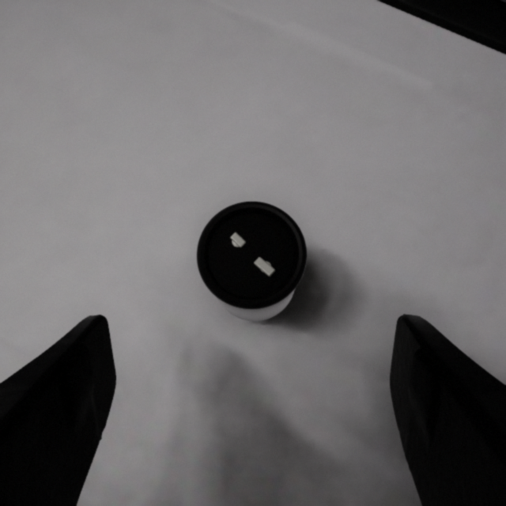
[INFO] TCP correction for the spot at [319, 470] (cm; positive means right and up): (2.0, -6.0)
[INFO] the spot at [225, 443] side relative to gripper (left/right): left
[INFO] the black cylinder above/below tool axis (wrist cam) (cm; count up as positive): 1.2
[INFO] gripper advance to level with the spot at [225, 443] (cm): 1.9
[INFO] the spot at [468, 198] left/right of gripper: right
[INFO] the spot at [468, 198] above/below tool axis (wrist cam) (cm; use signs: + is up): 1.1
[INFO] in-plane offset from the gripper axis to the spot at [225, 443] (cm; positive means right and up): (-1.0, -5.4)
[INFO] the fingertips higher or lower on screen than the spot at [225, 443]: higher
